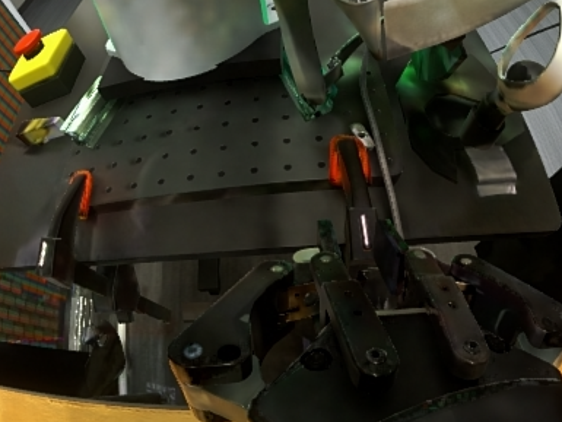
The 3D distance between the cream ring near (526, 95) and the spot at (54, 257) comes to 13.4 inches.
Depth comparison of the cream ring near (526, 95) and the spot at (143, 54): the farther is the spot at (143, 54).
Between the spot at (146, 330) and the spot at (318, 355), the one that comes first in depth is the spot at (318, 355).
